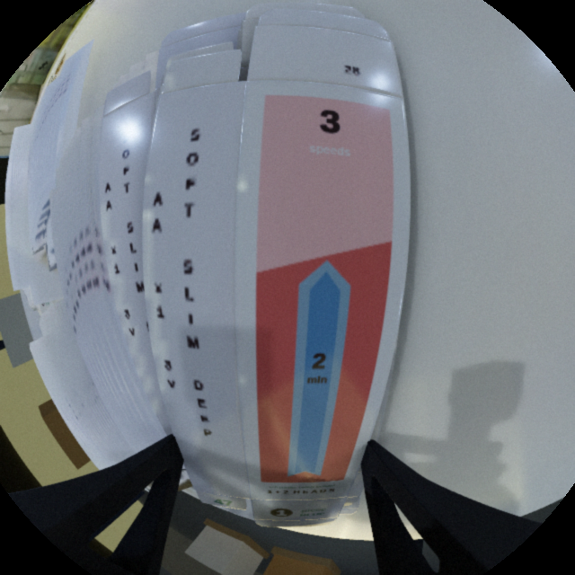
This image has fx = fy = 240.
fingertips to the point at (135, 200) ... 10.7 cm
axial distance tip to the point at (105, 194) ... 1.2 cm
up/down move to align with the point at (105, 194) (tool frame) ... 10.1 cm up
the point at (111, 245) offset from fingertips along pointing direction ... 1.2 cm
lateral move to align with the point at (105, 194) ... 6.3 cm to the left
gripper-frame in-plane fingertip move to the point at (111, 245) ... 5.9 cm to the left and 8.0 cm up
